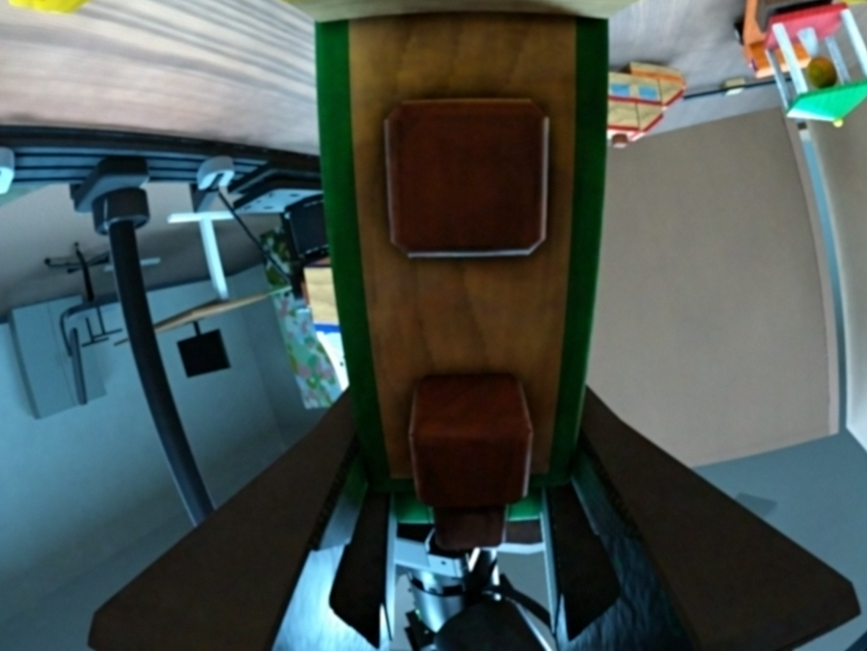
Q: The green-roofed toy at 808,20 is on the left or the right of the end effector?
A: right
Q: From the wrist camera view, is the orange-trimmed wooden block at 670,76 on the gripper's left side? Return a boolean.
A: false
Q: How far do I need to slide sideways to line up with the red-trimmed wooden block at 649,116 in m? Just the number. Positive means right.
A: +0.196
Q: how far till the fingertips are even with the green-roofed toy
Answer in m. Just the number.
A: 0.179
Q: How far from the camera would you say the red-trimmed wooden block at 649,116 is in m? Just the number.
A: 0.403
